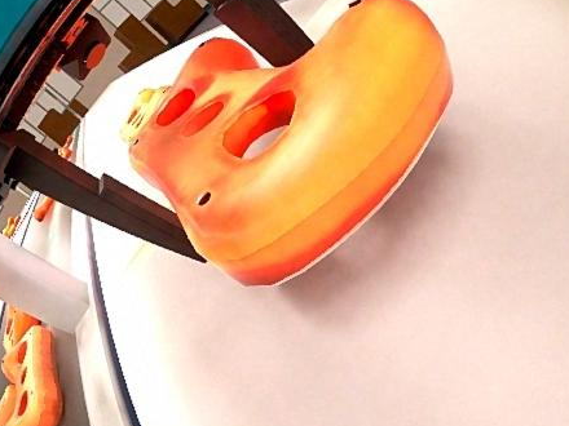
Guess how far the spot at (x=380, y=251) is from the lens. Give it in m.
approx. 0.108 m
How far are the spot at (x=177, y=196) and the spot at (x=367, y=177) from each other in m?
approx. 0.048 m
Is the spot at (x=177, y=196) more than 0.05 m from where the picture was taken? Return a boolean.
true
